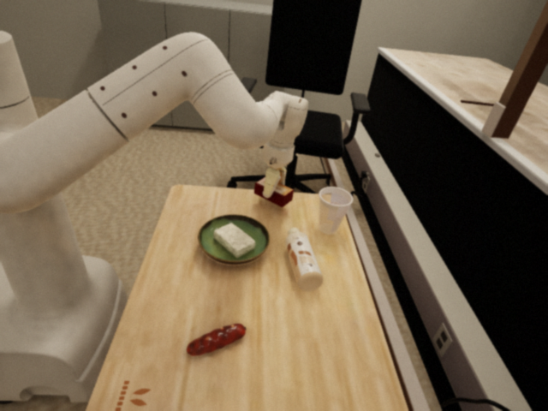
[request] Where along the depth axis is the small box at pixel (280, 191), counting from the camera, in centimetres? Roughly is fine. Return JSON.
[reply] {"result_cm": 114}
[request] depth of the surface at (509, 102)
(in centimetres) Roughly is fine. Return JSON.
[reply] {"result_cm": 110}
[request] What is the direct line distance between the white bottle at pixel (306, 280) and the small box at pixel (280, 191), in centimetres? Roughly is fine. Return JSON.
[reply] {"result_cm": 36}
[request] What's the depth to the green ceramic bowl at pixel (246, 224), in centimetres? Roughly is fine. Return JSON.
[reply] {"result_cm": 107}
[request] I'm trying to tell which is farther from the camera, the surface at (44, 410) or the white bottle at pixel (306, 280). Return JSON.
[reply] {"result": "surface at (44, 410)"}
